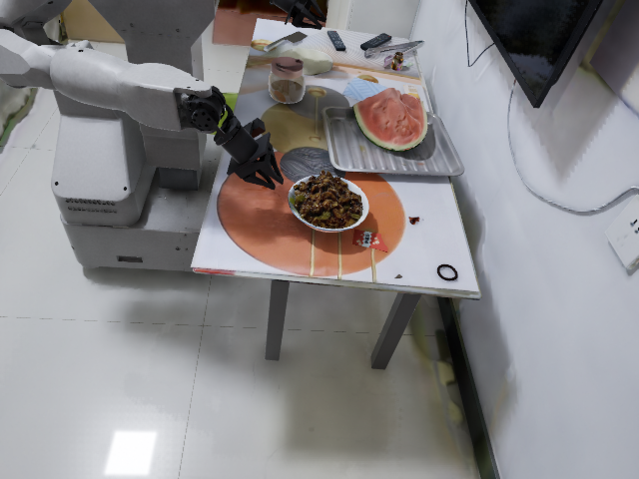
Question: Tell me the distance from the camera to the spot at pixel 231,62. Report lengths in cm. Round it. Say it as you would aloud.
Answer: Two hundred sixty centimetres

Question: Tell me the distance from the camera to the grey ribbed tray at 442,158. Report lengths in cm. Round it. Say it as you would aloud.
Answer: One hundred twenty-nine centimetres

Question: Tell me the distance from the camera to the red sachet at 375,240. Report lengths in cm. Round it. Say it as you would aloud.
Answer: One hundred four centimetres

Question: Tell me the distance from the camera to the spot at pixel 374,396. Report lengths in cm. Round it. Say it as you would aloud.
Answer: One hundred thirty-seven centimetres

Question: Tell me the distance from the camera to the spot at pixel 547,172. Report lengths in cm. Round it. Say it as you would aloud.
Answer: One hundred seven centimetres

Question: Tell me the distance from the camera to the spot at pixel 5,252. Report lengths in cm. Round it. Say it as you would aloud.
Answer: One hundred fifty-four centimetres

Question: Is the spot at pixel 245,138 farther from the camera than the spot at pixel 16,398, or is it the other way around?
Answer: The spot at pixel 16,398

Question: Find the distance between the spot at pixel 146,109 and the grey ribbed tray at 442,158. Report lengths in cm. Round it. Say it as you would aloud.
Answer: Seventy-eight centimetres

